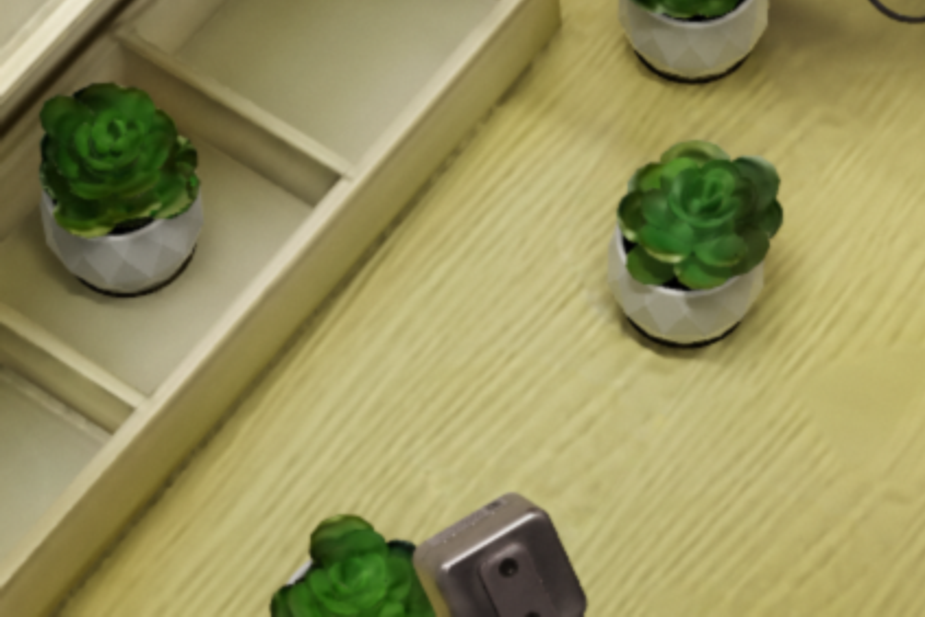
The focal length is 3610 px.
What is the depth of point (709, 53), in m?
1.516
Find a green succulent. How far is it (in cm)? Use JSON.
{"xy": [134, 195], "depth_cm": 141.6}
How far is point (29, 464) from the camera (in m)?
1.432
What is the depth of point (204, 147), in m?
1.513
